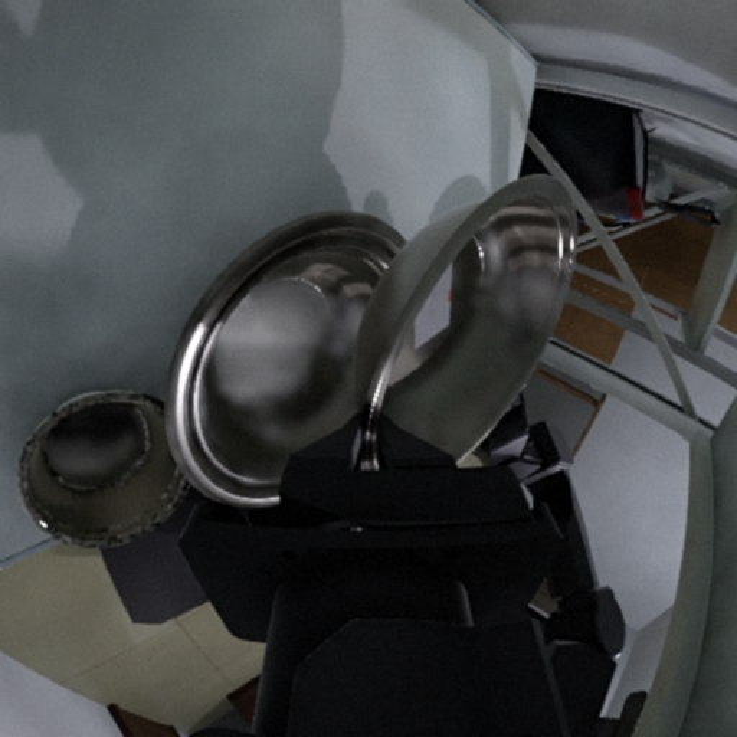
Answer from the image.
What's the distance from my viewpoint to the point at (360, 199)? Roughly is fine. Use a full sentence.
The point at (360, 199) appears at a camera distance of 32 cm.

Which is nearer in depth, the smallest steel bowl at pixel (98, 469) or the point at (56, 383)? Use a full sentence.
Between the smallest steel bowl at pixel (98, 469) and the point at (56, 383), the lens is nearest to the point at (56, 383).

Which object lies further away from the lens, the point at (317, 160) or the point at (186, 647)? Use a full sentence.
Between the point at (317, 160) and the point at (186, 647), the more distant from the lens is the point at (186, 647).

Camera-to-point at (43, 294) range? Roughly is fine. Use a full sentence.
The point at (43, 294) has a depth from the camera of 16 cm.

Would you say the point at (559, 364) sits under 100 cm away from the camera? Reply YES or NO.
YES

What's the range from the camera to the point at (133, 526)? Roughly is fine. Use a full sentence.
Judging by eye, the point at (133, 526) is 24 cm from the camera.

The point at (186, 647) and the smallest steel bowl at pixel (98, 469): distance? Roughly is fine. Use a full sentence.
The distance separating the point at (186, 647) and the smallest steel bowl at pixel (98, 469) is roughly 158 cm.

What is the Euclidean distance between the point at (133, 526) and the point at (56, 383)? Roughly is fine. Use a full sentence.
Between the point at (133, 526) and the point at (56, 383), the distance is 13 cm.

